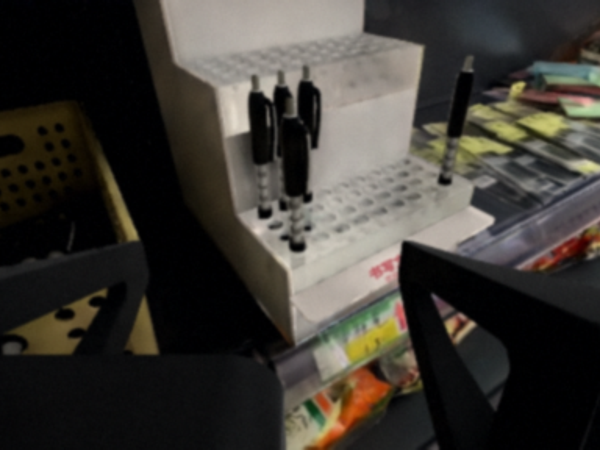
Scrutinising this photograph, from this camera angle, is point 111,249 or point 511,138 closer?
point 111,249

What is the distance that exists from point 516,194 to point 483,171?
59mm

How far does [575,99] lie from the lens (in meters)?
0.62

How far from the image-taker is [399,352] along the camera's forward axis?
1.729ft

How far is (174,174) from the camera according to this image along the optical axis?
493mm

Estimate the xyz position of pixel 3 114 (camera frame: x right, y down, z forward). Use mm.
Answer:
(-273, -101, 354)

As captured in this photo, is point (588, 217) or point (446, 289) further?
point (588, 217)

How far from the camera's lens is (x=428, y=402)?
9.6cm

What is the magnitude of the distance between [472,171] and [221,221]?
0.33 meters

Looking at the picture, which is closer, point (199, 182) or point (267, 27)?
point (267, 27)

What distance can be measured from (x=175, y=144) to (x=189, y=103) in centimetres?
8.9

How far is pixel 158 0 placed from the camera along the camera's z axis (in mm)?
255

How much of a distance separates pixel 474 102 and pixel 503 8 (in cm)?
17.9

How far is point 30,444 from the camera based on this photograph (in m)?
0.03

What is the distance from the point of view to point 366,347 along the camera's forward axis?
299 mm

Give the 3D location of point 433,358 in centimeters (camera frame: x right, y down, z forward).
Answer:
(3.4, 3.4, 9.6)

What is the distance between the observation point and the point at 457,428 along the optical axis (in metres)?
0.09
